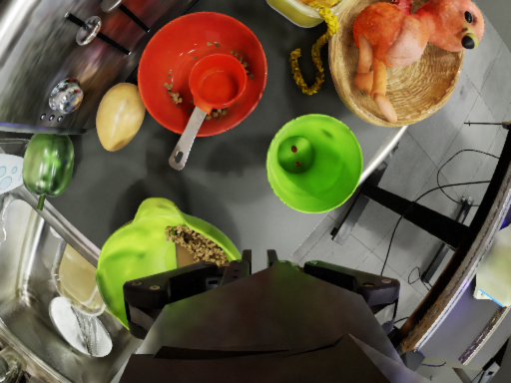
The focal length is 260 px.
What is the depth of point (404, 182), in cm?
120.6
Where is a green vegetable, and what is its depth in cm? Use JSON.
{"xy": [42, 170], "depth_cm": 24.9}
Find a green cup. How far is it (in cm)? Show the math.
Position in the image: (337, 179)
Endpoints: (279, 198), (349, 128)
Size in pixels = sqrt((349 - 279)**2 + (198 - 128)**2) = 99 px
Real size ~ 8.7 cm
Distance from the camera = focal length * real size / size in pixels = 260 * 8.7 / 99 = 22.8 cm
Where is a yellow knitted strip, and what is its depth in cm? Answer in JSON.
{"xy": [292, 60], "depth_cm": 28.7}
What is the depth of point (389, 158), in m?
1.106
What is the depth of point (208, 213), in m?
0.337
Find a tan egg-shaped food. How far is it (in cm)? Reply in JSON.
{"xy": [120, 101], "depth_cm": 24.3}
